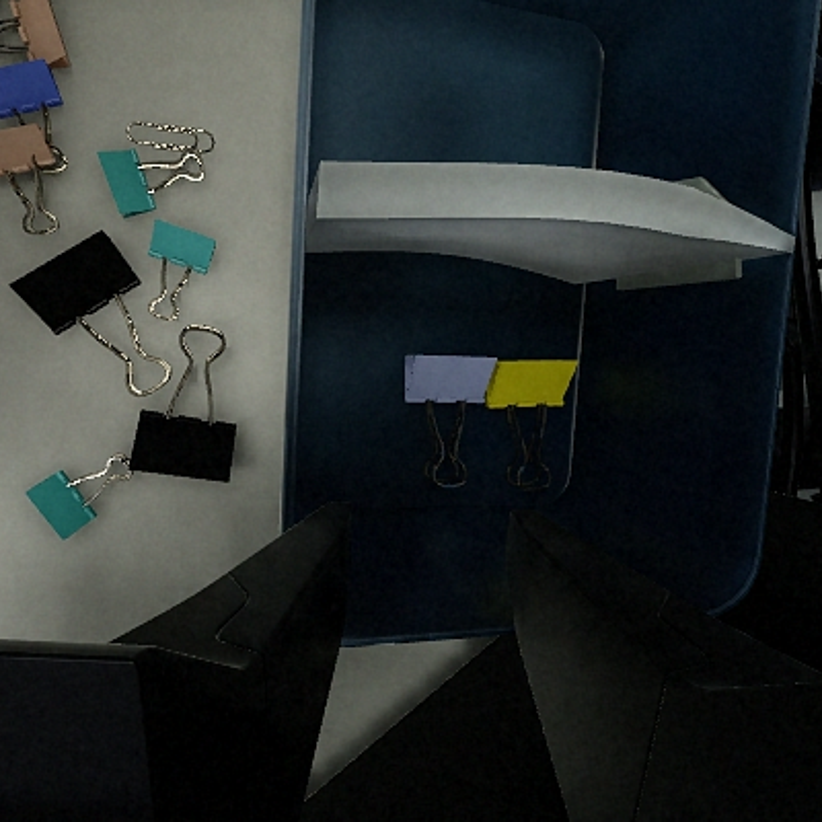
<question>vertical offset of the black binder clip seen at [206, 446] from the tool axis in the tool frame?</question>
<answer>Down by 0.026 m.</answer>
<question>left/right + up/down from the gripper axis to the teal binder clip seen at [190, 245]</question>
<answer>Left by 0.078 m / up by 0.042 m.</answer>
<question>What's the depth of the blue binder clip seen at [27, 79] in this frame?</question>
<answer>0.195 m.</answer>
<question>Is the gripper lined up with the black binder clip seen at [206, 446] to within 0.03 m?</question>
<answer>No.</answer>
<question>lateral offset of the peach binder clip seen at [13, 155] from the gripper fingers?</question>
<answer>Left by 0.127 m.</answer>
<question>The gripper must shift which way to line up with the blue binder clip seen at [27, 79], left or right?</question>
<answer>Left.</answer>
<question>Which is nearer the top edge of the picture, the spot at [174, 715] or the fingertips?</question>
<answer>The fingertips.</answer>
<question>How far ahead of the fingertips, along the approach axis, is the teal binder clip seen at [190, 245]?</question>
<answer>0.122 m.</answer>
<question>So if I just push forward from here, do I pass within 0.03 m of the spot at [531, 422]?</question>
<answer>No.</answer>
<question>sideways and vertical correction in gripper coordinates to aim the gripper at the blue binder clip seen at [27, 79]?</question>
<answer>Left by 0.123 m / up by 0.093 m.</answer>
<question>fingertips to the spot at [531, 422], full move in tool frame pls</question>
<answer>Right by 0.050 m / down by 0.030 m / forward by 0.146 m.</answer>
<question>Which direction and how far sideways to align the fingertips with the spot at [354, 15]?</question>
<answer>Left by 0.022 m.</answer>
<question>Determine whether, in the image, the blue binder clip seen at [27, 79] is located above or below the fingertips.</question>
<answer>Above.</answer>
